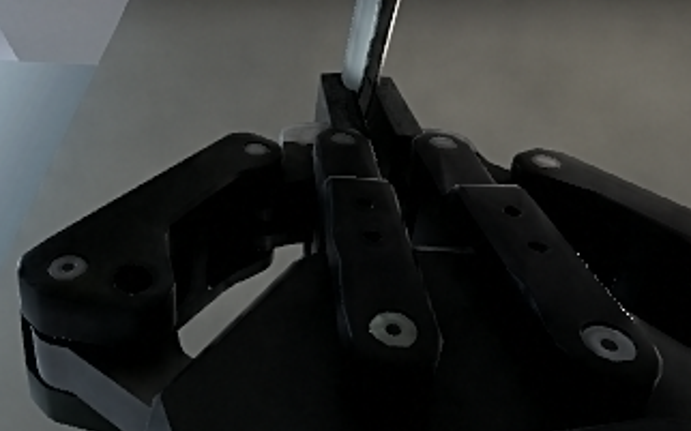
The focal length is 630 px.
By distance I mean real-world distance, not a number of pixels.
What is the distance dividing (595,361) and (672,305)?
0.178ft

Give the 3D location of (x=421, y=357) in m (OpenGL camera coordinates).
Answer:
(0.007, -0.015, -0.077)

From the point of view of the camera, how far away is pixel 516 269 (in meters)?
0.097

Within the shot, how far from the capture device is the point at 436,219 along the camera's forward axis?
12.2 cm

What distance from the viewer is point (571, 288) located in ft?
0.312

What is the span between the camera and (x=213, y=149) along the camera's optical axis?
0.392ft

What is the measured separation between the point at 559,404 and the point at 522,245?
24mm

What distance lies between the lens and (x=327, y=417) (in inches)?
3.03

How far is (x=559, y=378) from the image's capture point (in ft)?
0.286

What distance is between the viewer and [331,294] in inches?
3.71

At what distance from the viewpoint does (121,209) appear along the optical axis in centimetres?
9.9

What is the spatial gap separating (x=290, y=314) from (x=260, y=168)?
3.6cm

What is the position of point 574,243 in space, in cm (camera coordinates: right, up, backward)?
(4.2, -0.4, -14.0)

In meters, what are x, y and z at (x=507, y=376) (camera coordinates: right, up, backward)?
(0.018, -0.019, -0.088)

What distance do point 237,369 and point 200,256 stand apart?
3.6 cm

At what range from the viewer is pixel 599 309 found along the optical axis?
0.092 metres
